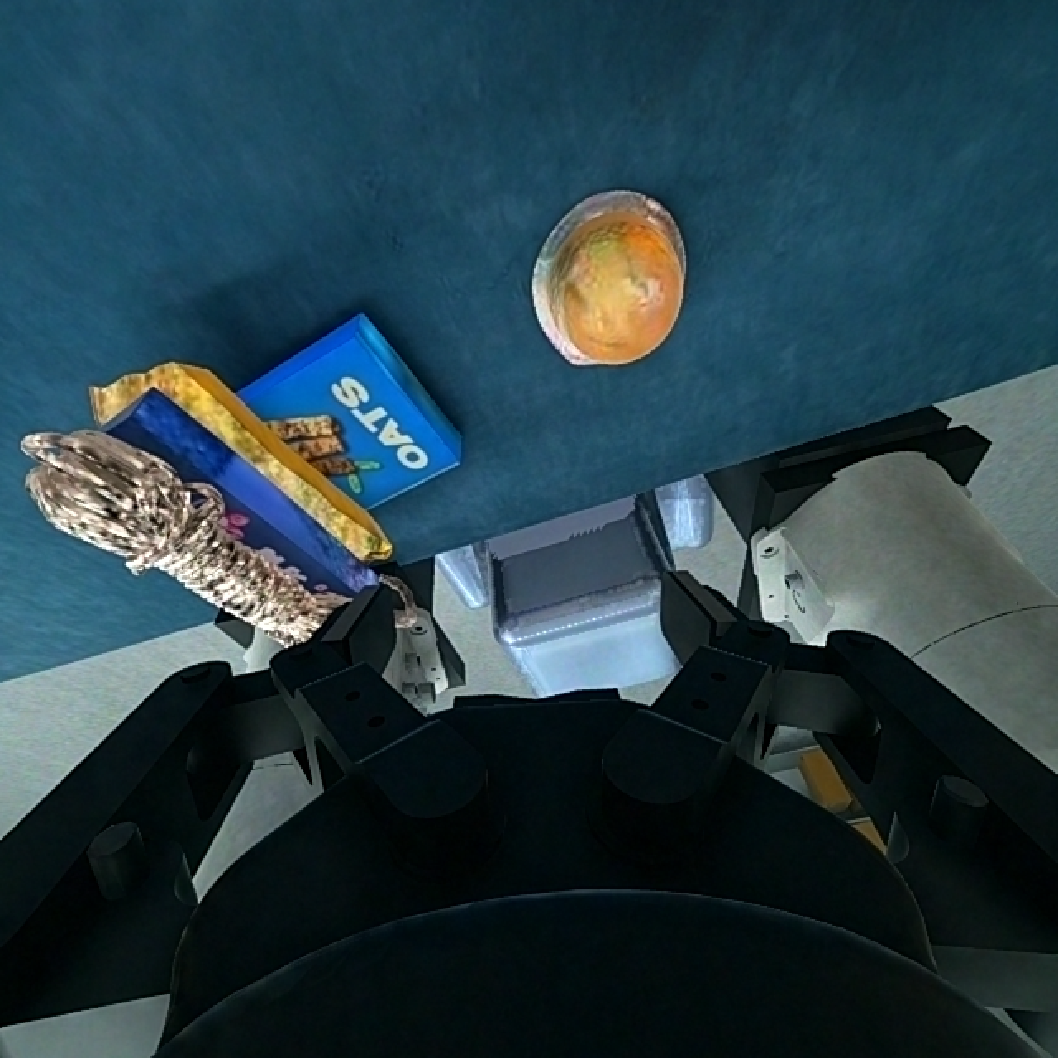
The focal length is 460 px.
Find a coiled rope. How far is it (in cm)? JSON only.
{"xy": [169, 529], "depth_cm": 20.2}
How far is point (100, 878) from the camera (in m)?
0.058
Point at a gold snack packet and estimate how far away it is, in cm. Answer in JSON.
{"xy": [250, 443], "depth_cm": 25.3}
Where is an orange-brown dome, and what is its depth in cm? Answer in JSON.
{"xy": [633, 271], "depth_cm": 22.9}
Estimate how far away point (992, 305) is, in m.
0.312
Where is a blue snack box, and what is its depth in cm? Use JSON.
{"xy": [359, 384], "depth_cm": 26.3}
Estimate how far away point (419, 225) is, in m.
0.244
